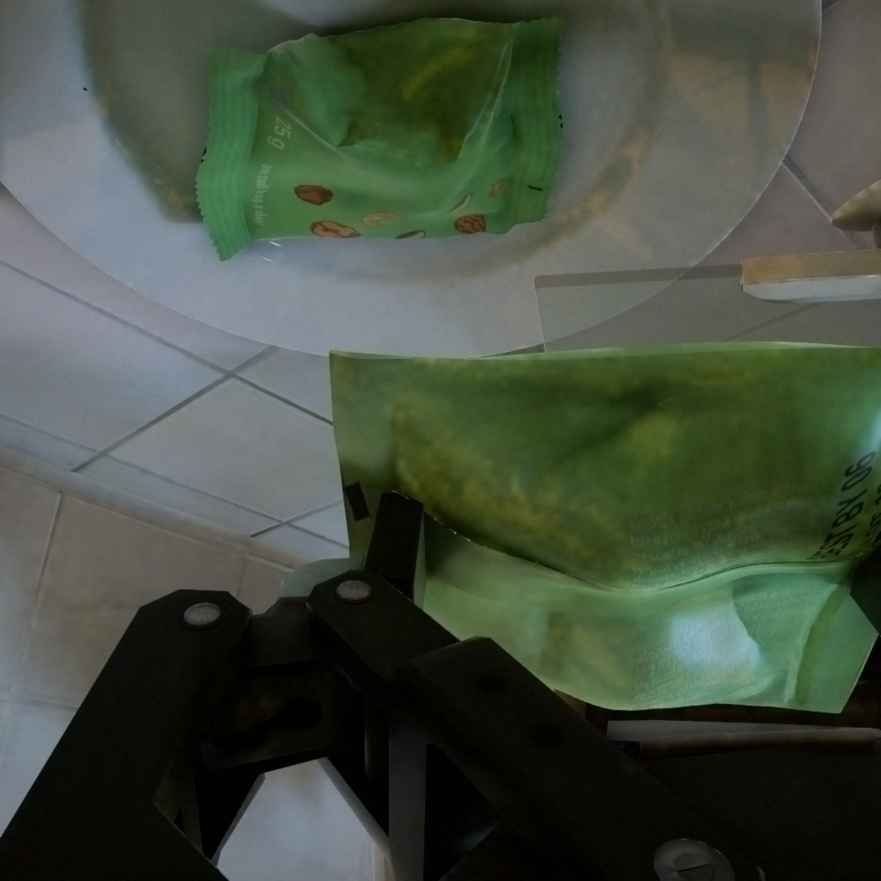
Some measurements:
Which way should the end effector shift to line up with the green packet @ (360, 143), left or right? -> left
Teleop check — nudging the hand 8 cm forward, would it still be short of the green packet @ (360, 143)? -> no
For the gripper to line up with the green packet @ (360, 143), what vertical move in the gripper's own frame is needed in cm? Digits only. Positive means up. -> +6.2
